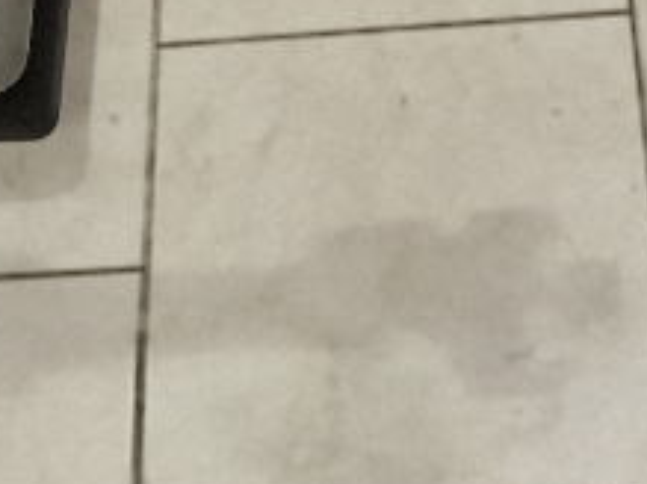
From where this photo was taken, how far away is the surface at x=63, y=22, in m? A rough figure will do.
~1.3 m
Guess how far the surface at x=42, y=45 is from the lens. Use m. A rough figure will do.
~1.3 m
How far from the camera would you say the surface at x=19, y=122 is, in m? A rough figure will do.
~1.2 m
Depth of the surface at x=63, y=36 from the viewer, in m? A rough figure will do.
~1.3 m
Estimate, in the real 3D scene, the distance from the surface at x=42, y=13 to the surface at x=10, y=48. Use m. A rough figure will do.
~0.1 m
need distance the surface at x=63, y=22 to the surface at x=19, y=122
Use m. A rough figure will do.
~0.1 m
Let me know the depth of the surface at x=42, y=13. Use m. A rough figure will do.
~1.3 m
